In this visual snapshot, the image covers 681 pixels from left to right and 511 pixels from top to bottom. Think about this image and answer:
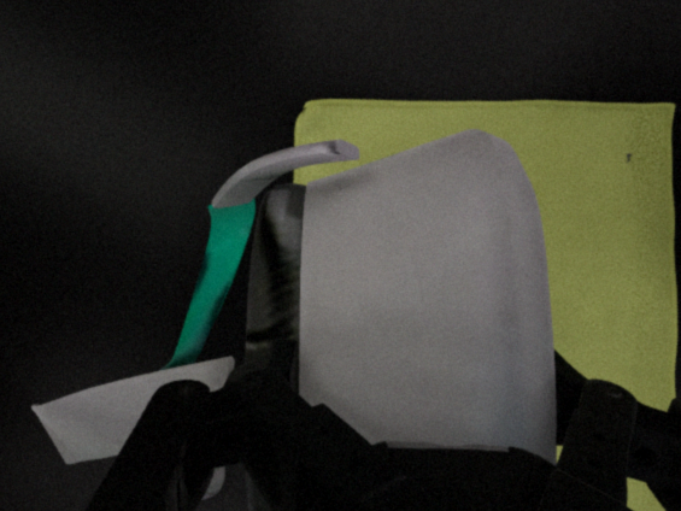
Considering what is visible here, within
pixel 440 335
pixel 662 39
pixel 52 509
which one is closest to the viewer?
pixel 440 335

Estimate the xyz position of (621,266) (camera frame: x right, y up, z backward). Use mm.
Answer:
(228, -9, -347)

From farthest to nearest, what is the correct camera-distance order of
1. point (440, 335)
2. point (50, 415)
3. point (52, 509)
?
point (52, 509) > point (50, 415) > point (440, 335)

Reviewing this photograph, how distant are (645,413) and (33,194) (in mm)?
410

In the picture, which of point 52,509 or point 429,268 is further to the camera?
point 52,509

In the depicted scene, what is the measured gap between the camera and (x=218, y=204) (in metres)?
0.197

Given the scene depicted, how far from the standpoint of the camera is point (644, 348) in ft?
1.114

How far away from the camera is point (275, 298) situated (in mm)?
143

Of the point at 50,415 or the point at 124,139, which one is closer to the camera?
the point at 50,415

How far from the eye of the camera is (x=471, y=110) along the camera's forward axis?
0.354 metres

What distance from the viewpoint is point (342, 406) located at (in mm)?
131

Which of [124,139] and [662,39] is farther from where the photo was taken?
[662,39]

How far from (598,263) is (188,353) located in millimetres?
324

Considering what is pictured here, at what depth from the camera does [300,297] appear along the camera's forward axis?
0.142 m

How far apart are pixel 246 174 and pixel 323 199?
3.2 centimetres

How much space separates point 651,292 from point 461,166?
0.981 feet

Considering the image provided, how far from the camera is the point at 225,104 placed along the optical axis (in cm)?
34.9

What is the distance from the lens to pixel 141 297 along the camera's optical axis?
33.0 cm

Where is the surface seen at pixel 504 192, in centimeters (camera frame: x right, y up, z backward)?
(4.9, 1.9, -12.9)

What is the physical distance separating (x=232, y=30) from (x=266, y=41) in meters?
0.031

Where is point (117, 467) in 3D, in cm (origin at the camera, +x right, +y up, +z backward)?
(-4.3, -4.1, -7.9)

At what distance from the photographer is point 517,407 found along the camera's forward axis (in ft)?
0.382

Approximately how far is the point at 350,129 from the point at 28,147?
0.876 ft
